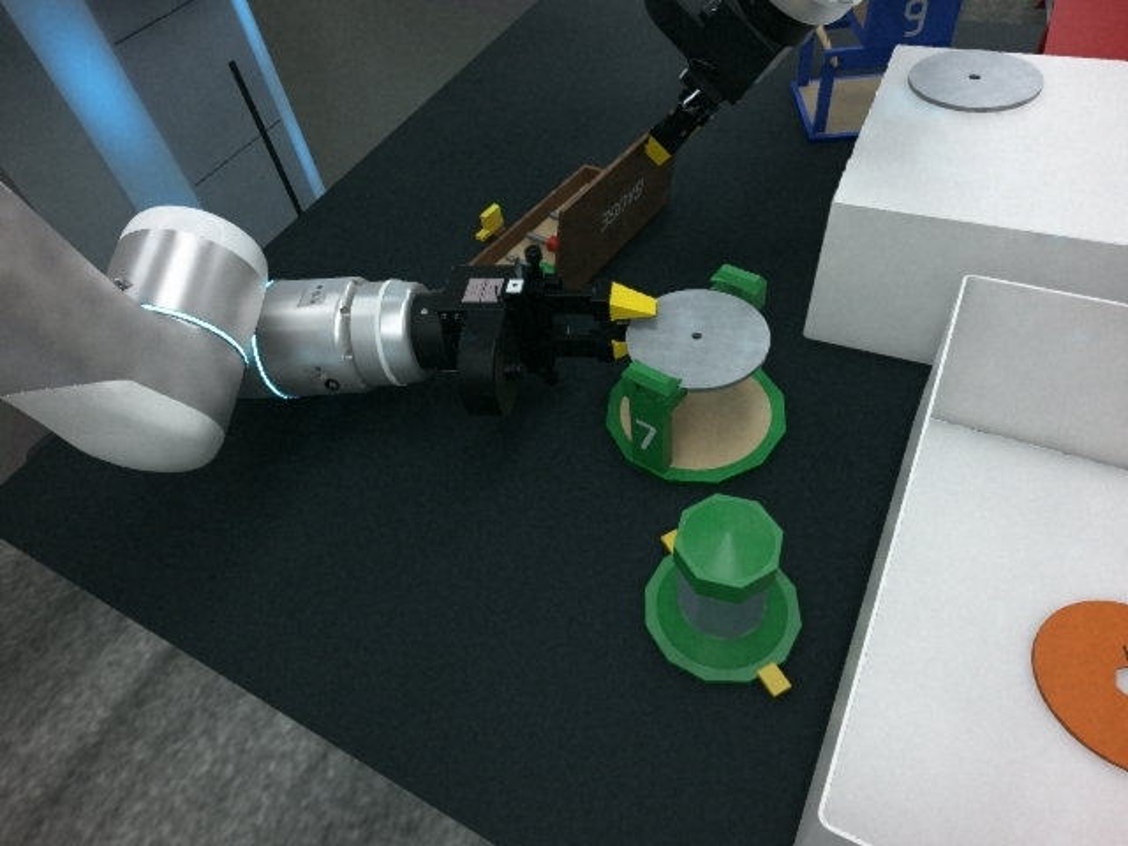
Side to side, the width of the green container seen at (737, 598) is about ten centimetres.
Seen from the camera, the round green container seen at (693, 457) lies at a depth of fifty-nine centimetres.
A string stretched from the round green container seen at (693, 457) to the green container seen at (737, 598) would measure eighteen centimetres.
